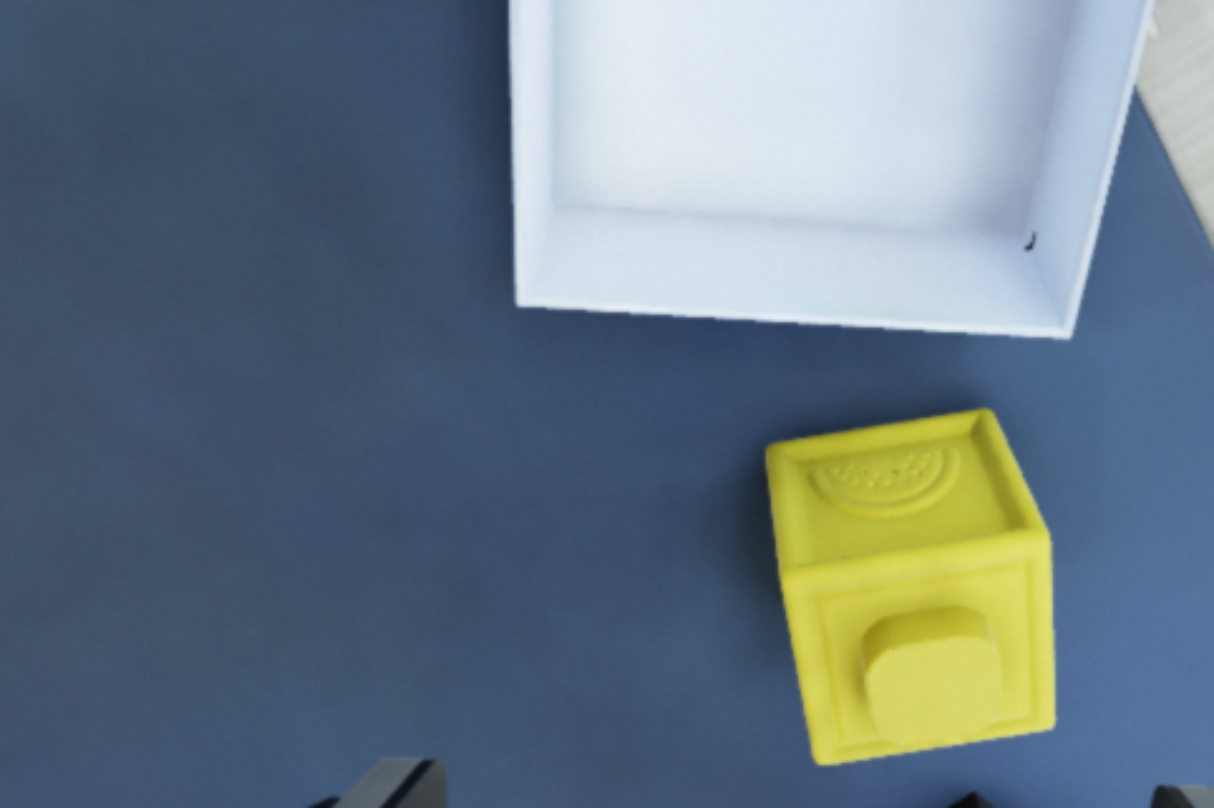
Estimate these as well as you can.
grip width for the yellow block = 5.1 cm
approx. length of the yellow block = 7.1 cm
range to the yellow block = 22.1 cm
